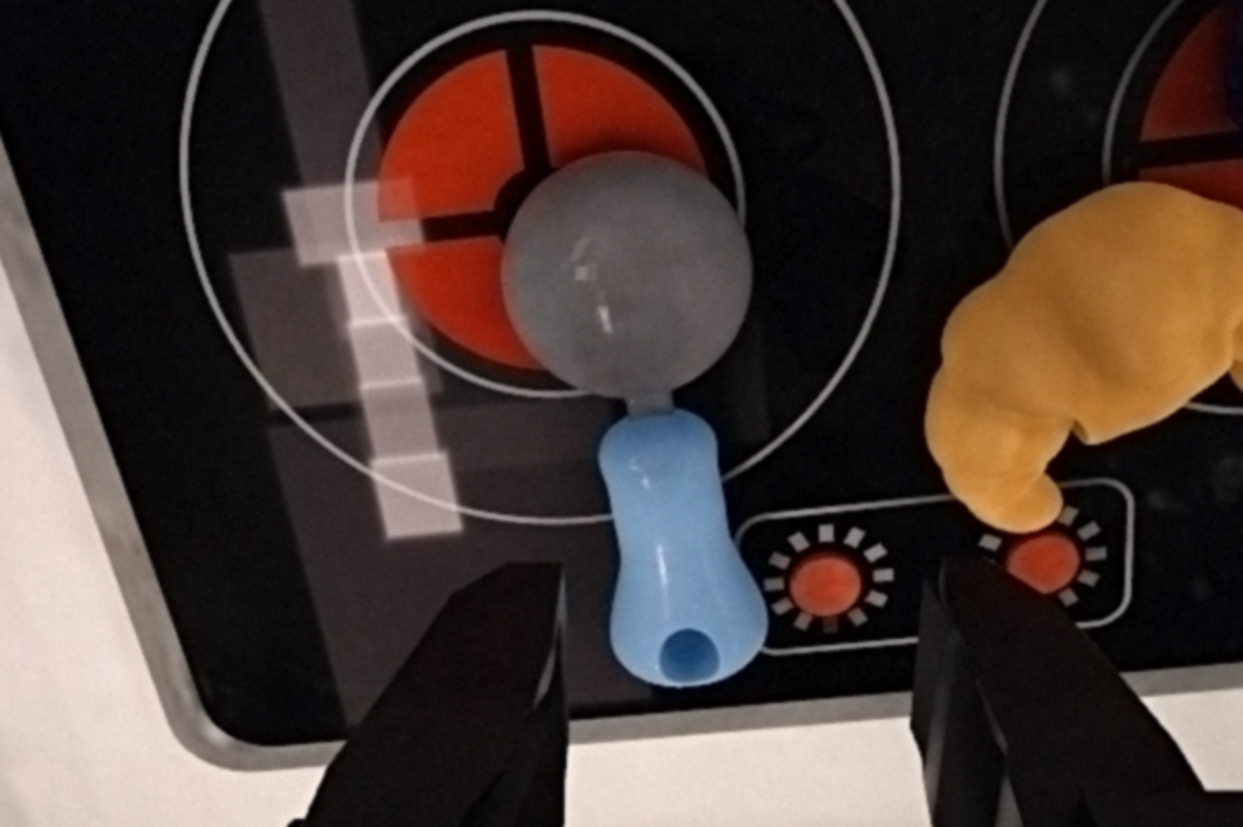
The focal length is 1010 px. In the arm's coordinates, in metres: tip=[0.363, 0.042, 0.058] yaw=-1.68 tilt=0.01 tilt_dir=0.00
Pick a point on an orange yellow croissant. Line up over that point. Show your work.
Orange yellow croissant: at (1235, 296)
Spot straight below the gripper: (715, 431)
Gap right in the picture ≈ 0.067 m
Gap up in the picture ≈ 0.030 m
Picture right, in the arm's axes = (cos(yaw), sin(yaw)) = (cos(-1.68), sin(-1.68)) = (-0.109, -0.994)
Picture up, in the arm's axes = (-sin(yaw), cos(yaw)) = (0.994, -0.109)
Move = gap right × picture right + gap up × picture up = 0.067 × (-0.109, -0.994) + 0.030 × (0.994, -0.109) = (0.023, -0.070) m
Target = tip + move = (0.363, 0.042) + (0.023, -0.070) = (0.386, -0.028) m
Length of the move = √(0.023² + (-0.070)²) = 0.074 m
Lined up already (within 0.02 m)? 0.074 ≥ 0.02, so no
